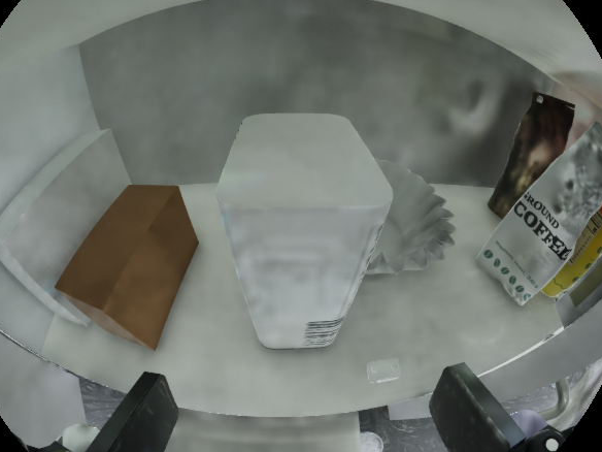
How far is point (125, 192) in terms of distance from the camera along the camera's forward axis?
19.3cm

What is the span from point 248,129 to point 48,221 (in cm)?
19.4

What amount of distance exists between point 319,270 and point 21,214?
226 millimetres

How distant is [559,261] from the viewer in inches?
5.37

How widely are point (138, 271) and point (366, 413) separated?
679mm

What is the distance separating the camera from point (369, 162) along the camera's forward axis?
0.096m

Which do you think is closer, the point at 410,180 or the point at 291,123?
the point at 291,123

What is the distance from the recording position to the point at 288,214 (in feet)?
0.248

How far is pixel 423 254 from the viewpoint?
184 millimetres

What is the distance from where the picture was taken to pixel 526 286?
17.8 cm

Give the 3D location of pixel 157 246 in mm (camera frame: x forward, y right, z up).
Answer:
(173, -117, -17)

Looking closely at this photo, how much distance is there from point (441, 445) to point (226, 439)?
686mm

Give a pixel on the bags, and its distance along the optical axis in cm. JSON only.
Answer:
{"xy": [533, 263], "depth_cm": 16.5}

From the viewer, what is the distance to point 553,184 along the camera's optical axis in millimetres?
131

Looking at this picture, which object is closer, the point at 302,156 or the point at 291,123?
the point at 302,156

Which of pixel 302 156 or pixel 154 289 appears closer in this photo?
pixel 302 156

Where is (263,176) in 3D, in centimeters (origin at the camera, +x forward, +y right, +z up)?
(8.6, -1.4, 1.8)

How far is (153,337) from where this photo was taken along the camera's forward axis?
0.533 feet
